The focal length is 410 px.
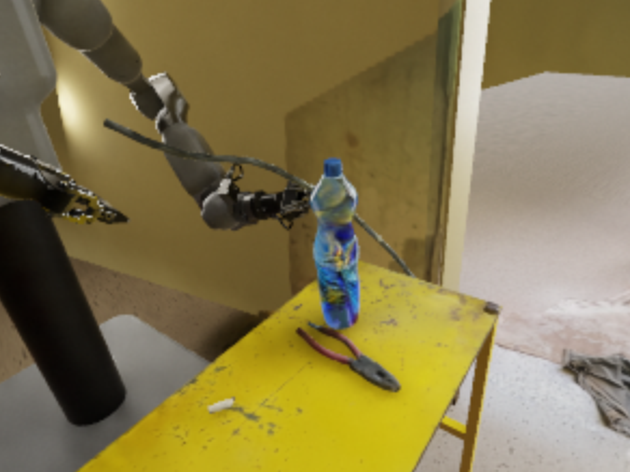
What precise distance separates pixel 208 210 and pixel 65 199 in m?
0.51

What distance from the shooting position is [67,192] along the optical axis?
0.47 m

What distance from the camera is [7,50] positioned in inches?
25.39

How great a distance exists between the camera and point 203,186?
1003mm

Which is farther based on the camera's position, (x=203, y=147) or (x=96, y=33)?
(x=203, y=147)

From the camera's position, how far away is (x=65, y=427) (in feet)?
3.18

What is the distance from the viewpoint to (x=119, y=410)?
3.273 feet

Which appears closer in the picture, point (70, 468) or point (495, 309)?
point (495, 309)

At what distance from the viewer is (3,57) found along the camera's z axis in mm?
643

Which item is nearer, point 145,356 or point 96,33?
point 96,33

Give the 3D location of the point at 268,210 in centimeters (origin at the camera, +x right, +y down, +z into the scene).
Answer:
(-11.0, -5.8, 92.9)

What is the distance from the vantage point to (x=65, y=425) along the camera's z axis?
975mm

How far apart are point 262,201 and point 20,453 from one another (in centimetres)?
74.7

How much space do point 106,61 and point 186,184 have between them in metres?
0.30

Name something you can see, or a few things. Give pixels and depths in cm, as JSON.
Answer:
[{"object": "blue water bottle", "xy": [339, 270], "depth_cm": 68.0}, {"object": "pliers", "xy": [382, 380], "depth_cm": 62.4}]

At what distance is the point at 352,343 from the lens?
697 mm

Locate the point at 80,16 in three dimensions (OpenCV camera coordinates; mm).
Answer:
(-411, -383, 737)

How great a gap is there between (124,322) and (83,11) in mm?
873
